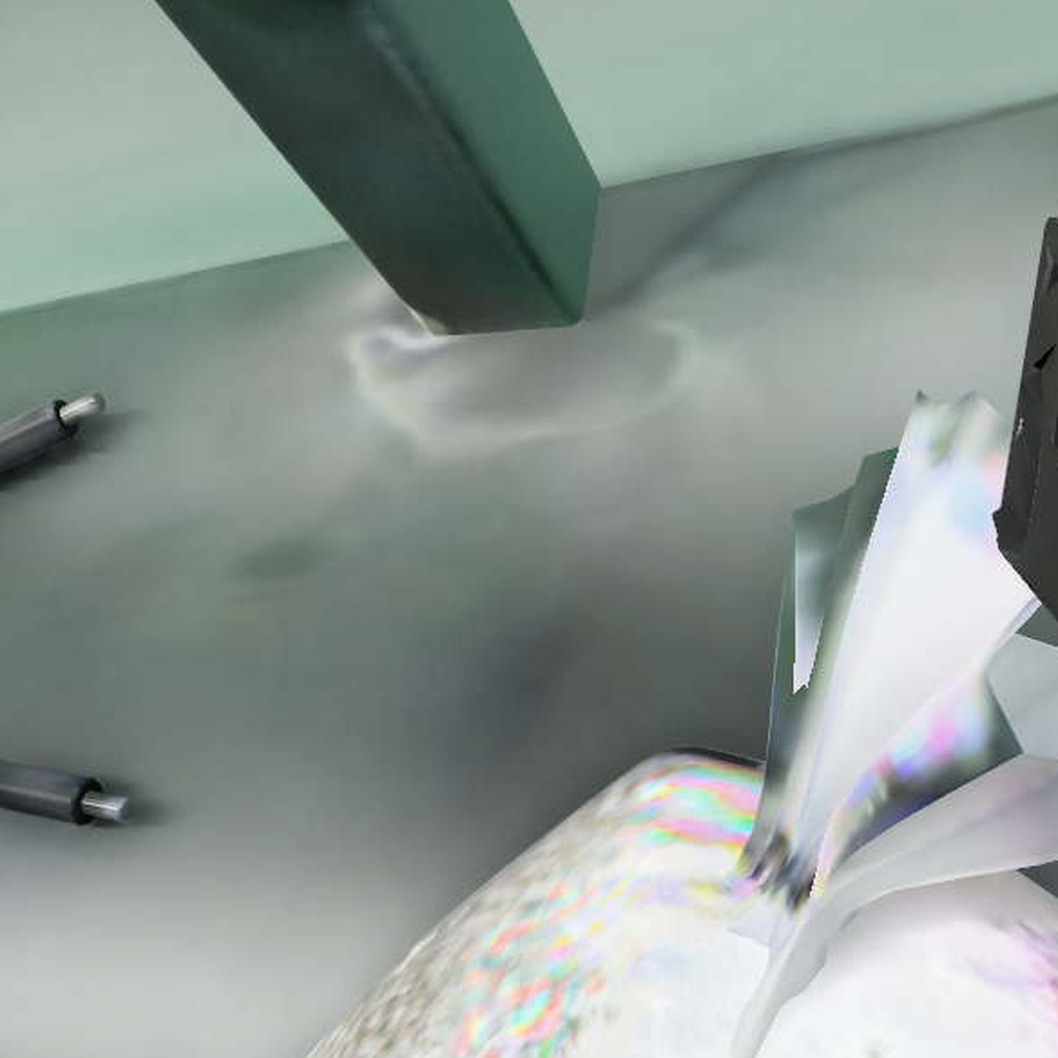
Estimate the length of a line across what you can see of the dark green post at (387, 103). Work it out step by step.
True size ~ 5.4 cm
Edge pixels: (299, 177), (510, 3)
Size in the image = sqrt((510 - 299)**2 + (177 - 3)**2) = 273 px
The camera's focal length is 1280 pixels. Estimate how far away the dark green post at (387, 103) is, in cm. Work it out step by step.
Depth = focal length * true size / size in the image = 1280 * 5.4 / 273 = 25.3 cm
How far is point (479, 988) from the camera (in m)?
0.202
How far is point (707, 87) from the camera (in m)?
0.326
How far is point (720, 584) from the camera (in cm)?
26.1
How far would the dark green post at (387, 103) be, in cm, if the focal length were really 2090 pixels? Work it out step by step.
Depth = focal length * true size / size in the image = 2090 * 5.4 / 273 = 41.3 cm
